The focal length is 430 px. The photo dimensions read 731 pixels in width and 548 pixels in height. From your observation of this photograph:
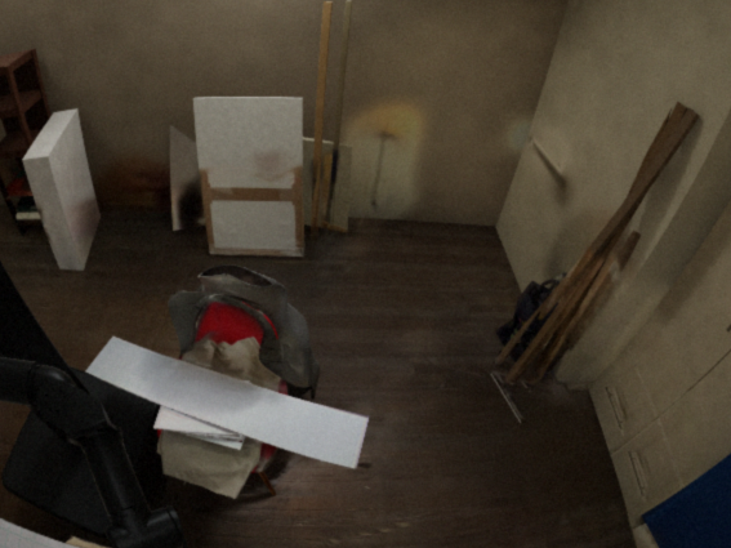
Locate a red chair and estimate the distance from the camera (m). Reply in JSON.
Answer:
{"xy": [235, 316], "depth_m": 1.389}

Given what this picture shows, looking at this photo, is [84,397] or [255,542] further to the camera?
[255,542]

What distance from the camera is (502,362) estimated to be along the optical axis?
215.2cm

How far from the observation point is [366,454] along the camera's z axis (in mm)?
1760

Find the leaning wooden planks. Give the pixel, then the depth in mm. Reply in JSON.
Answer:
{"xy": [561, 311], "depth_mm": 1725}

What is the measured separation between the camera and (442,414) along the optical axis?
192.6 centimetres

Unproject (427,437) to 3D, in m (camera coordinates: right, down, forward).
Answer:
(0.276, 0.743, 1.838)

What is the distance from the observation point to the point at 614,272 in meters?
1.592

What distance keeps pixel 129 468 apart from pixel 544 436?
72.64 inches

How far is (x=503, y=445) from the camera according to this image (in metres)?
1.824

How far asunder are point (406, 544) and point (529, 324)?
113.3 cm

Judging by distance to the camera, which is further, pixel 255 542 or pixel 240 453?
pixel 255 542

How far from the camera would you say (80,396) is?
0.579 m

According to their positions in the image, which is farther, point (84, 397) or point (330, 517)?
point (330, 517)

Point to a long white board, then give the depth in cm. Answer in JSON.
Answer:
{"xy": [316, 420], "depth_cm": 132.0}

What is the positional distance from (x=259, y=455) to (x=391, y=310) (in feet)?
4.071

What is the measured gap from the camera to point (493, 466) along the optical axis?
5.744 ft

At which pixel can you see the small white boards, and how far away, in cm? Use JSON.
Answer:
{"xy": [175, 420], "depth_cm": 122.0}

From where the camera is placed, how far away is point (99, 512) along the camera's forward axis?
44.71 inches

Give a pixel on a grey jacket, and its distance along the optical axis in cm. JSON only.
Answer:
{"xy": [301, 360], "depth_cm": 138.4}

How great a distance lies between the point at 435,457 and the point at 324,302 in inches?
39.84

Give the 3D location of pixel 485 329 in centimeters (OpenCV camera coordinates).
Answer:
(66.2, 30.9, 230.1)
